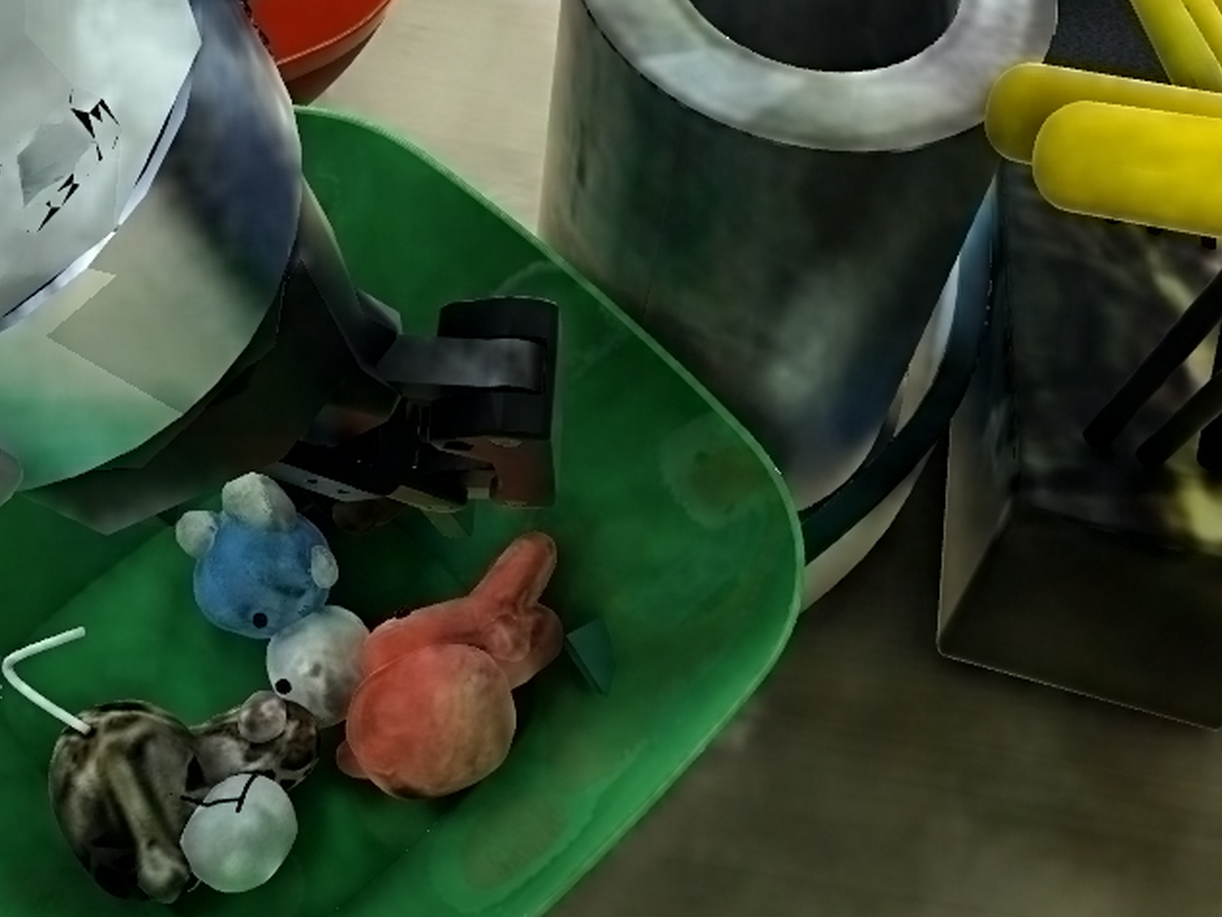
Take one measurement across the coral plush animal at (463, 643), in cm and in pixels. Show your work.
True span ~ 6.8 cm
Endpoints: (387, 793), (517, 537)
Span in pixels = sqrt((517 - 387)**2 + (793 - 537)**2) = 287 px
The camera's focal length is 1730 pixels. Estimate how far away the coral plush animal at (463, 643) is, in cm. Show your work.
Depth = focal length * true span / span in pixels = 1730 * 6.8 / 287 = 41.0 cm
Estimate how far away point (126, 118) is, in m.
0.190
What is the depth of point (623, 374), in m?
0.406
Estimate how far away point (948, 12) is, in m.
0.377
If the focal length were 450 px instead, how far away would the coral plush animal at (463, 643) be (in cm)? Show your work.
Depth = focal length * true span / span in pixels = 450 * 6.8 / 287 = 10.7 cm
